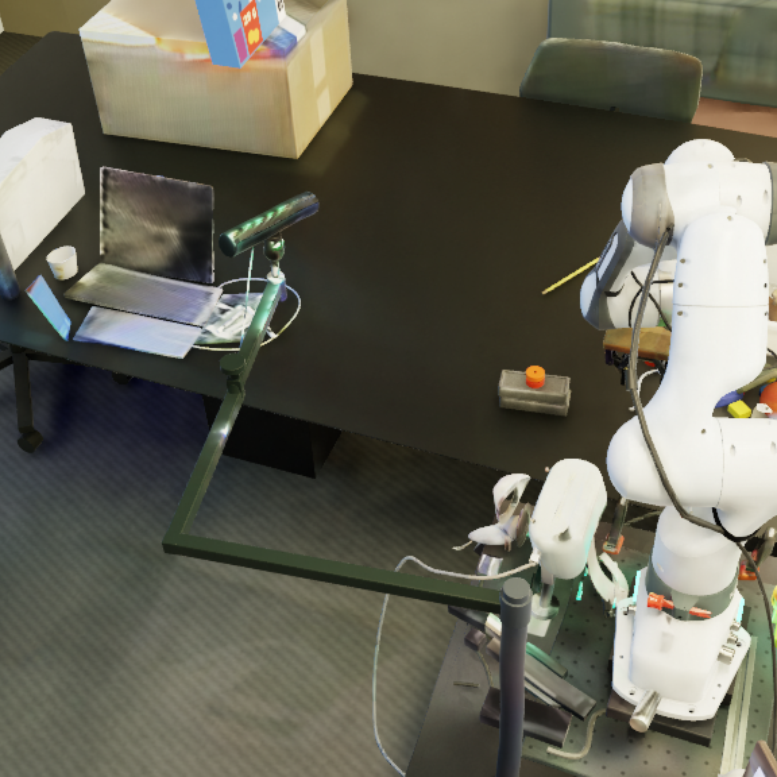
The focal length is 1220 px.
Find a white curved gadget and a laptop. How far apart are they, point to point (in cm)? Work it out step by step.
White curved gadget: pixel (514, 483), depth ≈ 181.8 cm
Laptop: pixel (150, 242), depth ≈ 263.9 cm
Offset across the image ≈ 81.0 cm
Depth offset = 263.9 − 181.8 = 82.1 cm
Straight-line distance = √(offset across the image² + depth offset²) = √(81.0² + 82.1²) = 115.3 cm
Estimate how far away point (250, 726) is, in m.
2.663
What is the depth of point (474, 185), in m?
2.817
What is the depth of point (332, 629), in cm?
283.2
